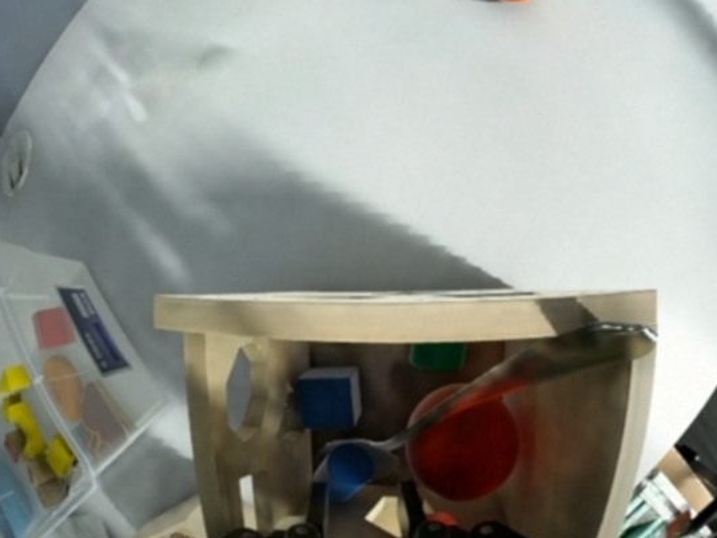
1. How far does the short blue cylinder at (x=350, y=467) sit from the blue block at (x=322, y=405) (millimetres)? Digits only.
39
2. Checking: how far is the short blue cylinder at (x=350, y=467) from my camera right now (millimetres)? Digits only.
177
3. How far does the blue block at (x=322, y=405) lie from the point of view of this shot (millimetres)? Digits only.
188
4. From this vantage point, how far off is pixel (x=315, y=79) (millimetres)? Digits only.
227
